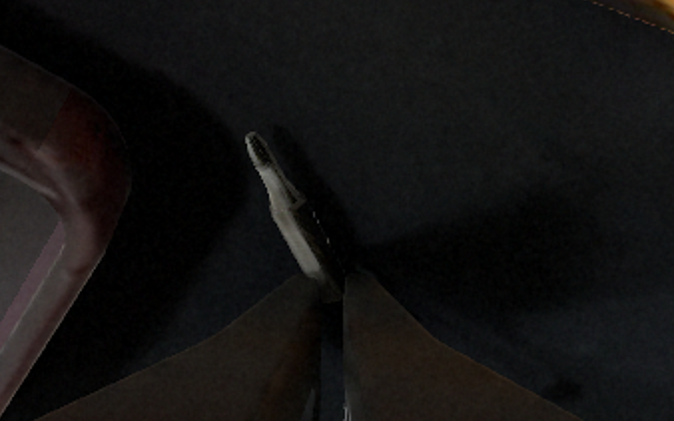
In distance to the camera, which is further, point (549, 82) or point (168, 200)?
point (168, 200)

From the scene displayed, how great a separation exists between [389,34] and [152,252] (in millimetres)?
46

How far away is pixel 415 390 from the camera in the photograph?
0.264 ft

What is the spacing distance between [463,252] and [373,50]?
0.094 ft

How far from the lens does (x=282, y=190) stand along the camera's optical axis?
120 millimetres

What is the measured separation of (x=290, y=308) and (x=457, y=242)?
0.025 metres

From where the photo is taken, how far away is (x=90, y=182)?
112 millimetres

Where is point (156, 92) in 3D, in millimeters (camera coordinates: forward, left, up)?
(120, 19, 13)

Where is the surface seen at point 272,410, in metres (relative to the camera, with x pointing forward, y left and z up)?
(0.084, 0.005, -0.015)

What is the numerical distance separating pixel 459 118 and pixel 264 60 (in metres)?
0.021

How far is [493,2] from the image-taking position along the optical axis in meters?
0.101

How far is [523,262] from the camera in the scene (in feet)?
0.410

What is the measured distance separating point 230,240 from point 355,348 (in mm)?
42

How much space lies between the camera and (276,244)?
0.131m

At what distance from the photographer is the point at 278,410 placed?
88 millimetres

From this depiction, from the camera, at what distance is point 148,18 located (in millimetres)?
113

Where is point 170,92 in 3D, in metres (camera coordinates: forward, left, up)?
(0.119, 0.018, 0.013)

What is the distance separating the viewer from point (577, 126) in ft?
0.360
